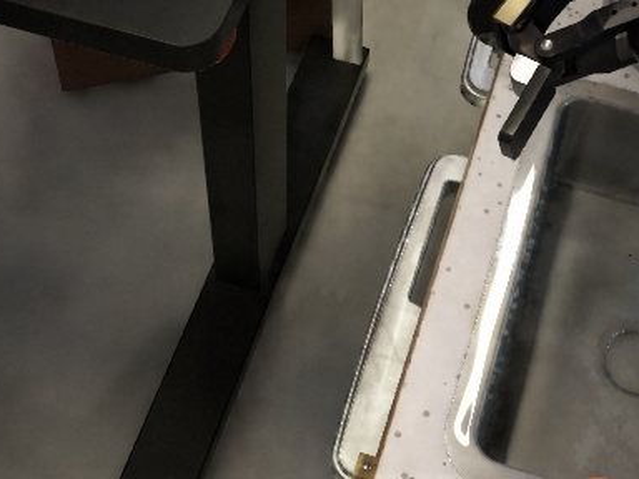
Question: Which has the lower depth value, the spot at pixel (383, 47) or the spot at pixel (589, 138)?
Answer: It looks like the spot at pixel (589, 138) is nearer.

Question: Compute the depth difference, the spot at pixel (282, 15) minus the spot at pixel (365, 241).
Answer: Looks like -0.32 m.

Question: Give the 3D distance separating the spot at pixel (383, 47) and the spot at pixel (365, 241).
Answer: It's about 0.27 m.

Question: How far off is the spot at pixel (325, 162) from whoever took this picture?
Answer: 1.29 m, roughly.

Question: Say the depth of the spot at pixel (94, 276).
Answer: 1.25 m.

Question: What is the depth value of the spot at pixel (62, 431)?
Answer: 1.16 m, roughly.

